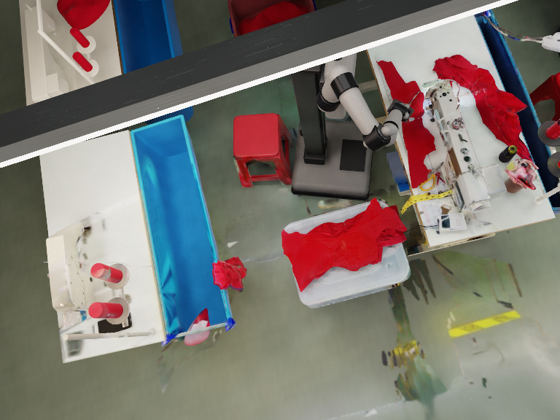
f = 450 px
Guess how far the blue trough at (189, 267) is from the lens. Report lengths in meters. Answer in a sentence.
From the lens, the blue trough at (189, 267) is about 2.47 m away.
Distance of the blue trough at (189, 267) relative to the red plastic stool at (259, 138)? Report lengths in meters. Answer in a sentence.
A string stretched from the red plastic stool at (259, 138) to the blue trough at (189, 267) would measure 0.82 m.
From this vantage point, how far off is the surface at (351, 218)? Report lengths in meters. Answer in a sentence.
Measured from the camera, the surface at (351, 218) is 2.21 m away.
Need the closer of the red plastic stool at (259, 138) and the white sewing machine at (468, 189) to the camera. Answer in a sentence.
Of the red plastic stool at (259, 138) and the white sewing machine at (468, 189), the one in front from the camera's view is the white sewing machine.
